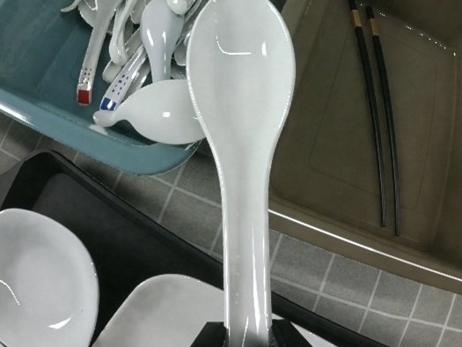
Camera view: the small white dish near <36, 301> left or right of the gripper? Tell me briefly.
Hmm, left.
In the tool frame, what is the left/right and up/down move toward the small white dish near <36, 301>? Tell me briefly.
Move the gripper 176 mm left and 75 mm down.
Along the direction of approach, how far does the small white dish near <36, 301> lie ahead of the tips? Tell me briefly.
Around 122 mm forward.
